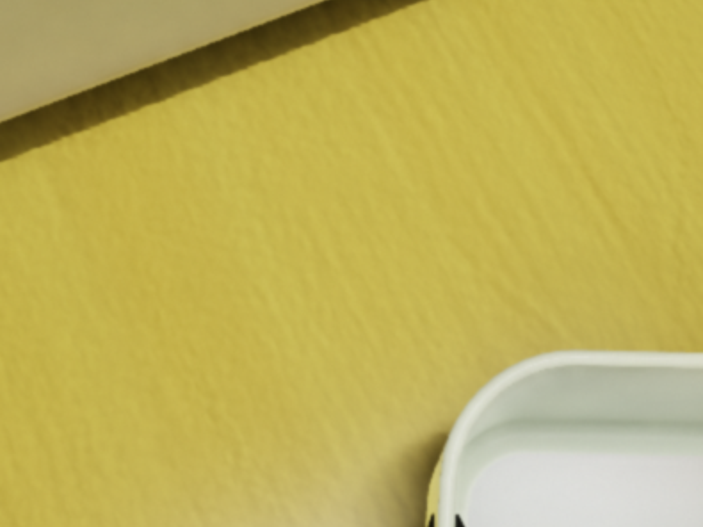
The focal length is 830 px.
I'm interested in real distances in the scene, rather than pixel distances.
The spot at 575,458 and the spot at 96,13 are 5 in apart.
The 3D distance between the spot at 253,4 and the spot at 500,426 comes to 4 in.
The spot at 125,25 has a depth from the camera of 7 in.
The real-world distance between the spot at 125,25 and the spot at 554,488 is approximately 5 in.
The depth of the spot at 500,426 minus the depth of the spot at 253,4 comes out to -1 in.
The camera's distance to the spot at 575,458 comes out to 6 in.
